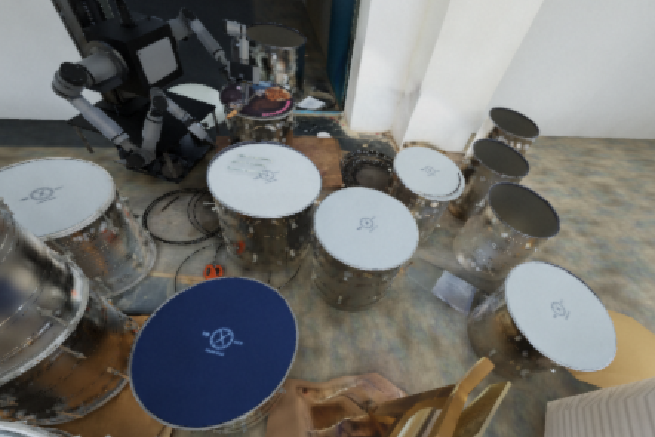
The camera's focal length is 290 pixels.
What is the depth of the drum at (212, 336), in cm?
84.9
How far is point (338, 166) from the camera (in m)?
2.131
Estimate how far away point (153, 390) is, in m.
0.758
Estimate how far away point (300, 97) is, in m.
2.521
